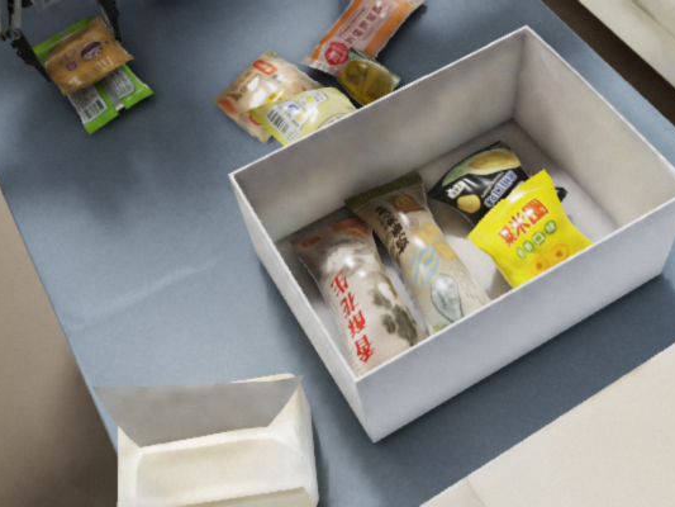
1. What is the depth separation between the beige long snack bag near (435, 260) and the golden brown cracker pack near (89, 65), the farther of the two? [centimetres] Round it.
About 16 cm.
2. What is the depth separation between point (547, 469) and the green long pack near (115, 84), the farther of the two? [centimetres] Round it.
About 35 cm.
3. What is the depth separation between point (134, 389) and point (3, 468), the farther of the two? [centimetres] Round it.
About 74 cm.
